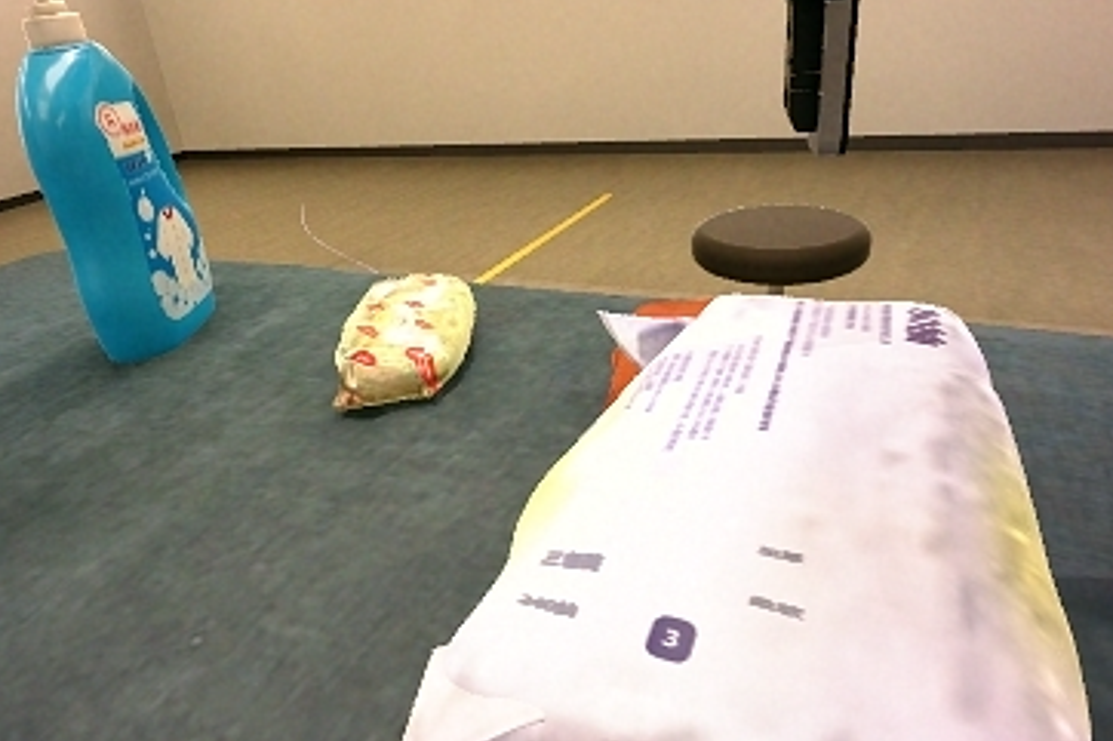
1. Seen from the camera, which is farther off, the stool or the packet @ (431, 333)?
The stool.
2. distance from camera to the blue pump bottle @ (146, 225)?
~516 mm.
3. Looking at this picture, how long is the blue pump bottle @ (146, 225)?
~217 mm.
